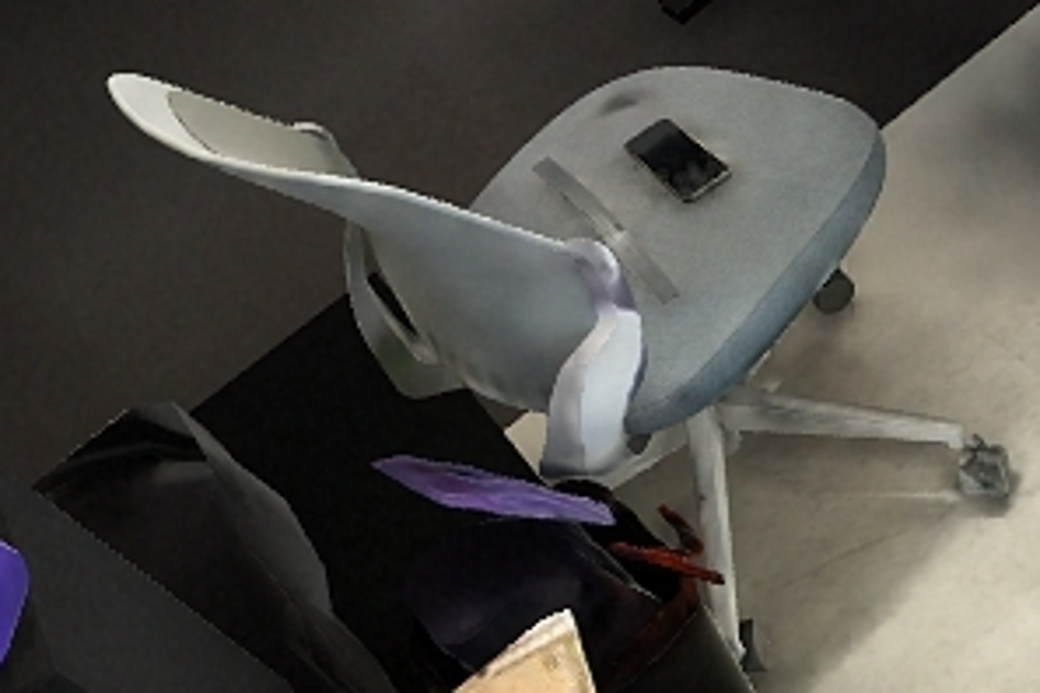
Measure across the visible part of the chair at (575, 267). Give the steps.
True size ~ 51.6 cm
Edges: (455, 388), (763, 80)
Apparent size = sqrt((763 - 455)**2 + (388 - 80)**2) = 436 px
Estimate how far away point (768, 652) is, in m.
1.66
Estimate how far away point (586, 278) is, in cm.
123.5
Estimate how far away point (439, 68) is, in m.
2.71
